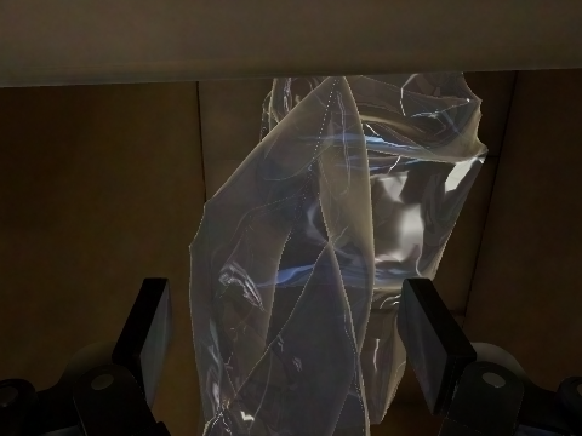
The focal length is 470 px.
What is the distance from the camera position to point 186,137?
285 mm

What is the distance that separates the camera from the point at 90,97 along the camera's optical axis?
155 millimetres

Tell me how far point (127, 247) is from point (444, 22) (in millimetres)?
175

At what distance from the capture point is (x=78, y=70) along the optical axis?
0.172ft

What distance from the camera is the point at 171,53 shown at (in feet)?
0.162

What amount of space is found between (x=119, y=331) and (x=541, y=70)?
0.837 feet

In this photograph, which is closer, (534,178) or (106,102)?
(106,102)

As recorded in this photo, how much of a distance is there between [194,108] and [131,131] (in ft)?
0.376

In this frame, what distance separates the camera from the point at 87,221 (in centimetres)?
15.7

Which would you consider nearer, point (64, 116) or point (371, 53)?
point (371, 53)

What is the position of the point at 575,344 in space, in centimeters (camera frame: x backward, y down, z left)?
(-22.8, 5.9, -13.2)

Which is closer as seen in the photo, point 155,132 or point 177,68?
point 177,68

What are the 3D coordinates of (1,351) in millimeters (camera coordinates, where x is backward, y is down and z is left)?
(-113, 33, 72)

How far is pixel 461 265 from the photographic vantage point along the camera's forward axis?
36.3 cm

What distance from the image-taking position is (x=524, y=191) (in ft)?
0.931

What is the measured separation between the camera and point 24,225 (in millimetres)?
120

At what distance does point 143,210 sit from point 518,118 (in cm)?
22.7
